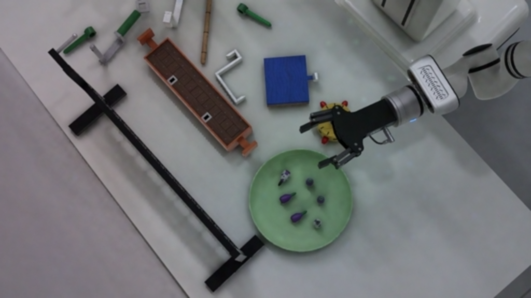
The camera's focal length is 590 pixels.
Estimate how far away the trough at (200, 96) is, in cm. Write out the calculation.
Physical size ≈ 32.9 cm
Edges: (142, 33), (251, 151)
Size in pixels = √((251 - 142)² + (151 - 33)²) = 161 px
Distance from the camera = focal length · physical size / size in pixels = 590 · 32.9 / 161 = 120.6 cm
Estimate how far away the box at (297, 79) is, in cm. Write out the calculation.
Physical size ≈ 10.6 cm
Edges: (265, 82), (319, 78)
Size in pixels = √((319 - 265)² + (82 - 78)²) = 54 px
Distance from the camera = focal length · physical size / size in pixels = 590 · 10.6 / 54 = 115.8 cm
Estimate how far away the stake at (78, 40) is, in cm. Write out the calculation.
Physical size ≈ 8.1 cm
Edges: (63, 53), (94, 29)
Size in pixels = √((94 - 63)² + (53 - 29)²) = 39 px
Distance from the camera = focal length · physical size / size in pixels = 590 · 8.1 / 39 = 122.5 cm
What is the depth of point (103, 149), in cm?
117.0
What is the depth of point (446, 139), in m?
1.143
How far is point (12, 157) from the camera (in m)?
0.732
